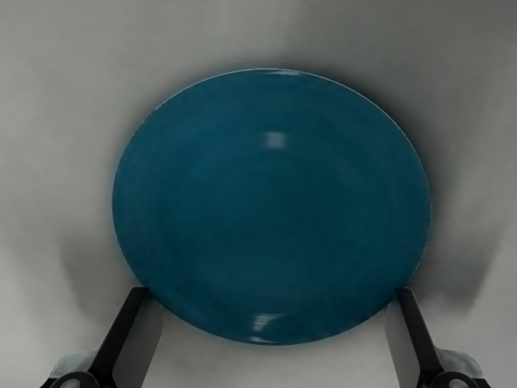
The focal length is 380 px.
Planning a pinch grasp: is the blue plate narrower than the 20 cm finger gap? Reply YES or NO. YES
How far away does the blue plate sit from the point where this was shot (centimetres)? roughly 12.7 cm
